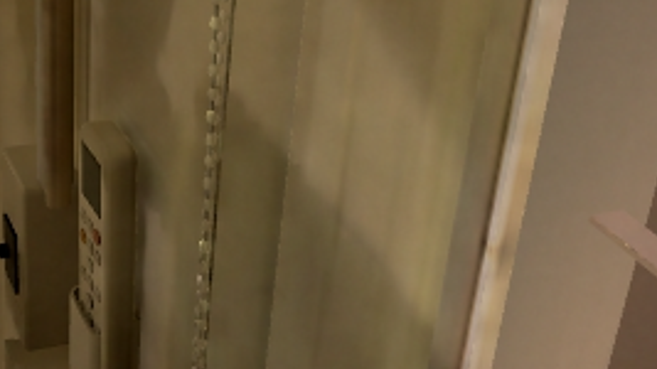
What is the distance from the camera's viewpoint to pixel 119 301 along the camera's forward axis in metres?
0.644

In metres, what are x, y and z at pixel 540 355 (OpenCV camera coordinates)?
(0.061, 0.050, 0.356)

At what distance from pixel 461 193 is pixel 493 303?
0.031 meters

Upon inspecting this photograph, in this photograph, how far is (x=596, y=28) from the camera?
30.6cm

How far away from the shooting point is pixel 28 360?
799 mm

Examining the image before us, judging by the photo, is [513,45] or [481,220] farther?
[481,220]

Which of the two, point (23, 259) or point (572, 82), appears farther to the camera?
point (23, 259)

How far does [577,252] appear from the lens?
34.2 cm

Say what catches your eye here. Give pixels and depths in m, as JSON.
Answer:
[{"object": "white air conditioner remote", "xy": [109, 291], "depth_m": 0.639}, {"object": "roller window blind", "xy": [205, 227], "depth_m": 0.387}]

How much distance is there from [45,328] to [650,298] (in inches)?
19.66

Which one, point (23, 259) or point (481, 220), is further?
point (23, 259)

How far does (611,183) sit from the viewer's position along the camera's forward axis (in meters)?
0.335

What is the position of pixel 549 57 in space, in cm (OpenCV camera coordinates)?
(5.3, -3.0, 29.4)

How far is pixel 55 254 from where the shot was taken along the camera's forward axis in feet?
2.470

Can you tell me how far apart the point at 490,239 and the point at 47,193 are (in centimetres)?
46.4

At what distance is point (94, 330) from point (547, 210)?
1.277 ft

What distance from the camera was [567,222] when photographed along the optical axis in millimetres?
334

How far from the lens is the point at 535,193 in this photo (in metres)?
0.324
